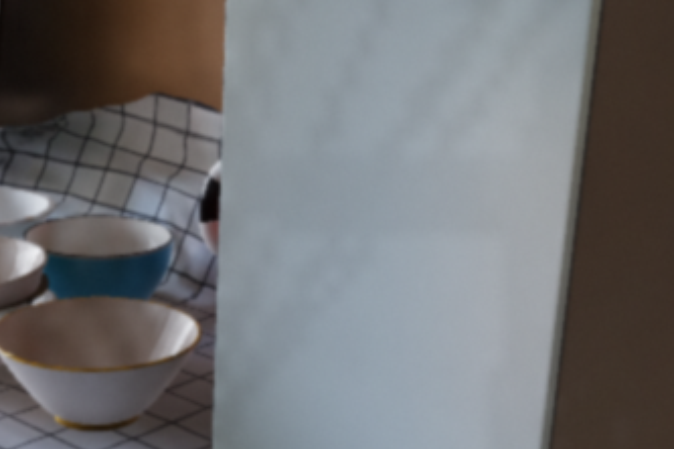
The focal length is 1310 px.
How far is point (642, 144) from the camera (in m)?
0.58
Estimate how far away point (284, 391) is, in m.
0.69
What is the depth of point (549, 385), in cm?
56.8
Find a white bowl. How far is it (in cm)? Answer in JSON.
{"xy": [120, 363], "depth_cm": 102.9}
